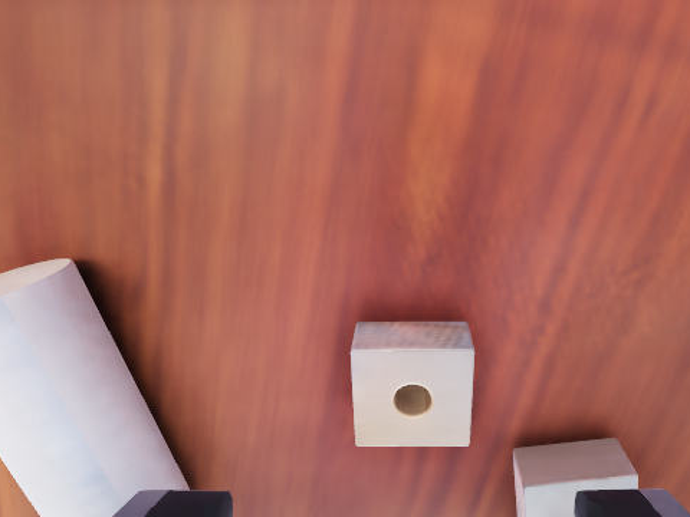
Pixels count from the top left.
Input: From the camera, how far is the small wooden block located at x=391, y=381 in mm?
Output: I'd estimate 114 mm.
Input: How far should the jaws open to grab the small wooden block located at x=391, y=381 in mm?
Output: Probably around 29 mm.
